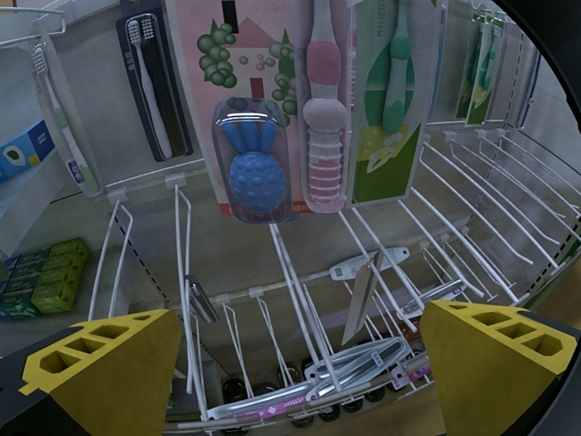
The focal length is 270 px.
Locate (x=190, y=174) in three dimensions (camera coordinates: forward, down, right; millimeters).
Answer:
(382, -66, -149)

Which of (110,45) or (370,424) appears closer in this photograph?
(110,45)

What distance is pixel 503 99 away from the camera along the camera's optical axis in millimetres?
450

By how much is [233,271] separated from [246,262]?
38 mm

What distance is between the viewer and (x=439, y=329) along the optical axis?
78mm

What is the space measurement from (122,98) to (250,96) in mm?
301

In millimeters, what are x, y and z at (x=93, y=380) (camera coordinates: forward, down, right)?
(43, 38, -46)

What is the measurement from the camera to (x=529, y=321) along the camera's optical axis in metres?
0.05

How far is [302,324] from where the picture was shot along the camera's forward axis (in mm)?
244

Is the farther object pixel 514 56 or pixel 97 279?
pixel 514 56

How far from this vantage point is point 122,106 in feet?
0.99

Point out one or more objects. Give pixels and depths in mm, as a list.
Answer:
- green package [395,144]: 184 mm
- hanging white green pack [72,146]: 223 mm
- hanging black pack [160,128]: 290 mm
- clear blister pack [361,350]: 485 mm

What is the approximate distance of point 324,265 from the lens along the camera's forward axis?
0.64m

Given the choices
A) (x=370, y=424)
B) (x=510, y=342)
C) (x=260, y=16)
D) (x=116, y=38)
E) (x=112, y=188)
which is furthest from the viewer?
(x=370, y=424)

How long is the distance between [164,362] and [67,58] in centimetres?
39.9

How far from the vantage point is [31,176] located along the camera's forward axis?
204mm

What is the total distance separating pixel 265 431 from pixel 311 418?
0.19m

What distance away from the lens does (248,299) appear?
615 mm
